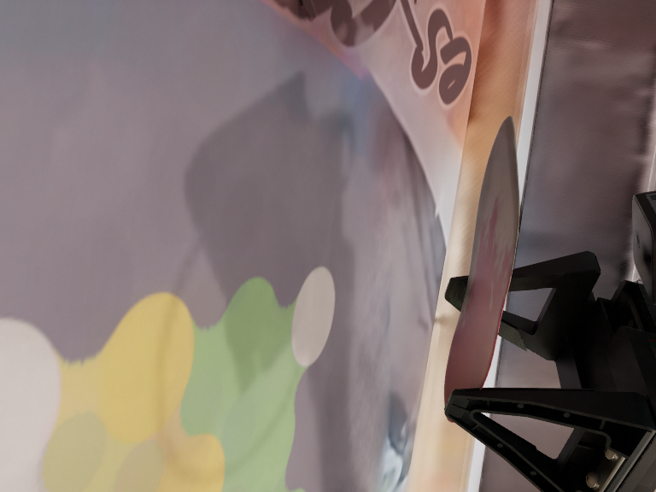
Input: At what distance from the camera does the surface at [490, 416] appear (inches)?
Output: Its depth is about 36.7 in.
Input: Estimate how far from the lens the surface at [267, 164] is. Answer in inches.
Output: The depth is 15.5 in.
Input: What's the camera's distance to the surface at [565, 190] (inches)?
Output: 34.7 in from the camera.
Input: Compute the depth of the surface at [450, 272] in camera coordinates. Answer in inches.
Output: Around 32.8 in.
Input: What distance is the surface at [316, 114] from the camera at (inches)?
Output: Somewhere near 17.3 in.
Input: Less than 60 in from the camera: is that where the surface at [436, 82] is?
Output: yes
